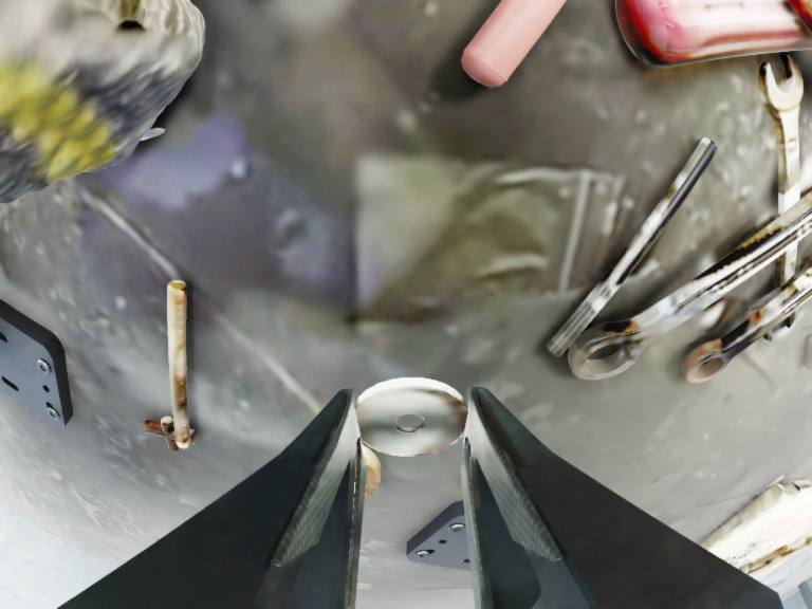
The gap between the jaw tips and the ring spanner located at column 714, row 351 is about 13.5cm.
The TCP reaches the steel punch located at column 616, row 271 after a tool-frame translation of 7.1cm right, 1.9cm up and 4.2cm forward.
To aim the arm at the open spanner located at column 778, row 110, jog it 13.5cm right and 8.7cm up.
For the TCP to aim directly at the pink handled pliers located at column 496, row 47, the required in-plane correction is 2.2cm right and 8.5cm up.
The approach-axis offset between the TCP and the pink handled pliers located at column 496, row 47 is 3.3cm.
